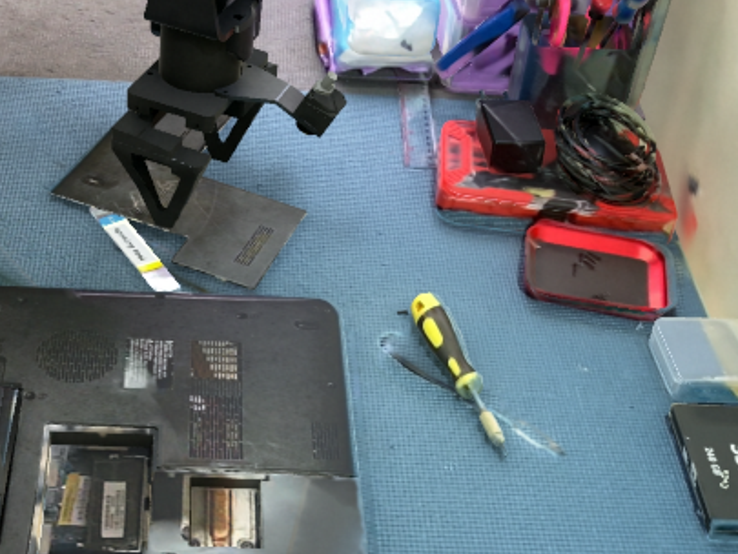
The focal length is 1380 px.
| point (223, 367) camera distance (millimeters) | 850 |
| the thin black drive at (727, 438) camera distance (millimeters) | 875 |
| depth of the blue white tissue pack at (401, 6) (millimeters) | 1165 |
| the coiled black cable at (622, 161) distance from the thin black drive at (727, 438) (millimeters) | 240 |
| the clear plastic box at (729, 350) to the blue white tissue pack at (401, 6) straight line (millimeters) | 417 |
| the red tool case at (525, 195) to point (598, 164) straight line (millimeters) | 62 |
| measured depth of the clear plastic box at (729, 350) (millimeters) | 939 |
